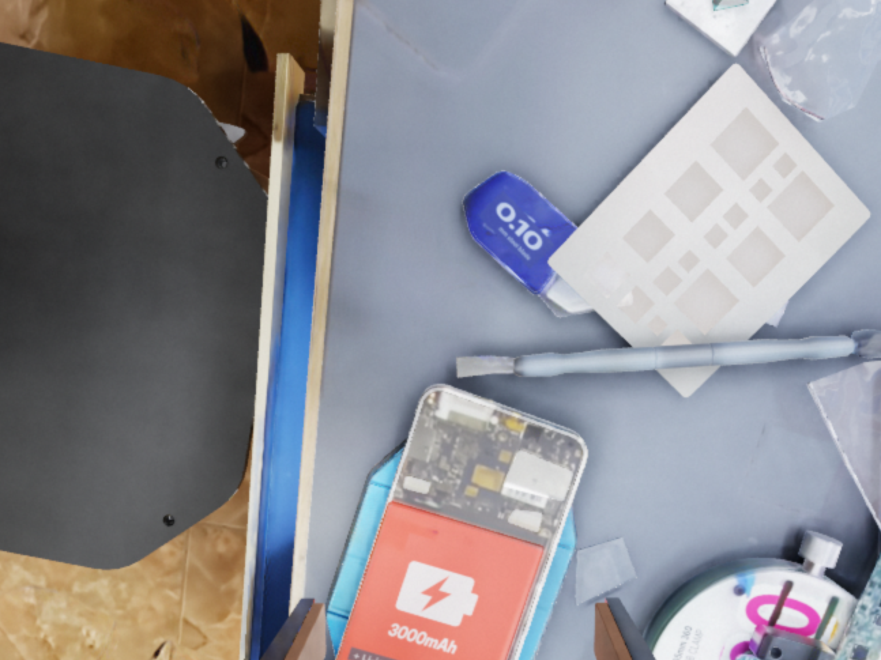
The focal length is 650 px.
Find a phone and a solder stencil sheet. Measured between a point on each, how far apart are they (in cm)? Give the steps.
Phone: pixel (463, 502), depth ≈ 26.1 cm
Solder stencil sheet: pixel (657, 271), depth ≈ 25.8 cm
Gap in the image plane ≈ 12.1 cm
Depth gap = 26.1 − 25.8 = 0.3 cm
Total distance = √(gap in the image plane² + depth gap²) = √(12.1² + 0.3²) = 12.1 cm
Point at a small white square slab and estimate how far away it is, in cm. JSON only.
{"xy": [701, 15], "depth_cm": 24.8}
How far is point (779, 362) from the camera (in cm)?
26.8
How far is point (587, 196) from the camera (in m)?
0.260
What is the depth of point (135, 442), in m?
0.686
